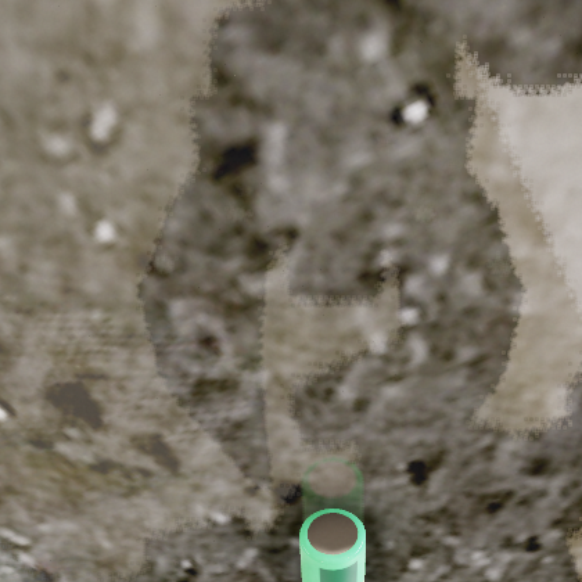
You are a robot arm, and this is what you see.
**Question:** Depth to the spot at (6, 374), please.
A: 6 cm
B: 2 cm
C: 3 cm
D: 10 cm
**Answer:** D

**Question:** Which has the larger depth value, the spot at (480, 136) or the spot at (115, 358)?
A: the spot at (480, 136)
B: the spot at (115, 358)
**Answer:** B

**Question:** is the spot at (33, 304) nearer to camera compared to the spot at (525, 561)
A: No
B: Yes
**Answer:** B

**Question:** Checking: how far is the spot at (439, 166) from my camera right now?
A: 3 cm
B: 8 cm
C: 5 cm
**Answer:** B

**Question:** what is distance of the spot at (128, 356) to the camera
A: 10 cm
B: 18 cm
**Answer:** A

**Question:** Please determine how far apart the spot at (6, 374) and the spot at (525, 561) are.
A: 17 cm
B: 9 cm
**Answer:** B

